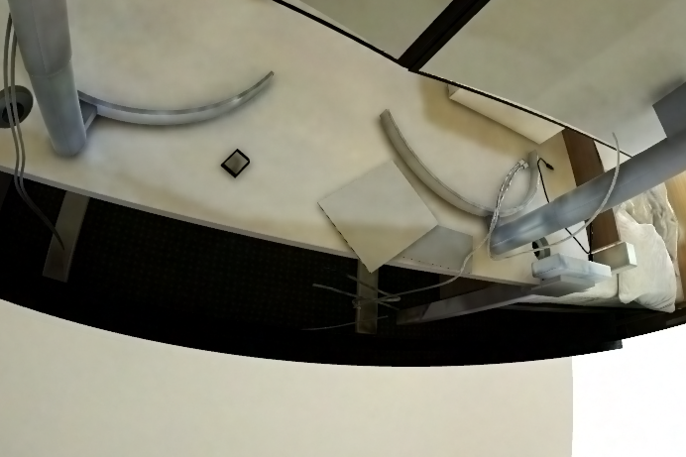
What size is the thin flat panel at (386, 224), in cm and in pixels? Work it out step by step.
Real size: about 11.5 cm
Edges: (354, 181), (404, 248)
Size in the image = sqrt((404 - 354)^2 + (248 - 181)^2) = 84 px
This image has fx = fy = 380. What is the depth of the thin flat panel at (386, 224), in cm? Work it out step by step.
Distance from the camera = focal length * real size / size in the image = 380 * 11.5 / 84 = 52.0 cm
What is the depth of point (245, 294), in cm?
130.2
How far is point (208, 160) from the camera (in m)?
0.45
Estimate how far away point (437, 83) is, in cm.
71.7
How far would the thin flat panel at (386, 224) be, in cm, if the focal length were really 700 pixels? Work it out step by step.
Distance from the camera = focal length * real size / size in the image = 700 * 11.5 / 84 = 95.8 cm
